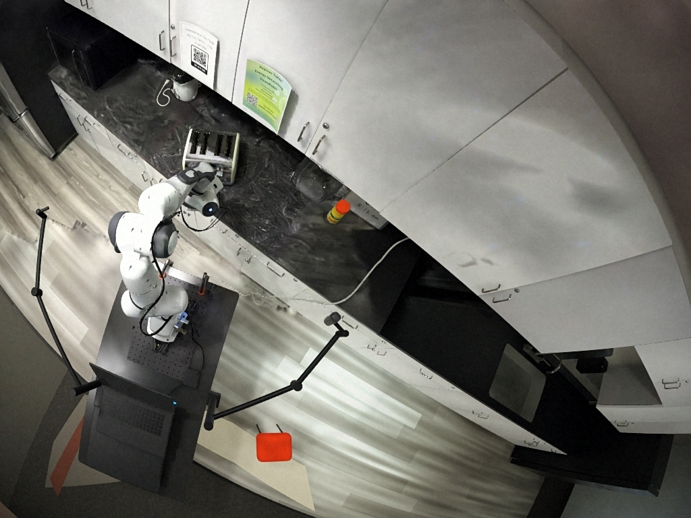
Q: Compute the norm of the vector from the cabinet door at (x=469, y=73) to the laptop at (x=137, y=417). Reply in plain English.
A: 1691 mm or so.
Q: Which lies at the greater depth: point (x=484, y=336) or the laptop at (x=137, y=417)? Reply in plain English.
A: Point (x=484, y=336) lies farther out.
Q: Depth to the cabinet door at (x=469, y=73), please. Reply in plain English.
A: About 618 mm from the camera.
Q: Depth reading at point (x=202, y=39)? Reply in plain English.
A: That's 901 mm.
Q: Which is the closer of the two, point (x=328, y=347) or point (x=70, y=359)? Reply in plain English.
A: Point (x=328, y=347), I think.
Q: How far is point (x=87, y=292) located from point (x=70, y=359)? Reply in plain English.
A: About 526 mm, straight-line.
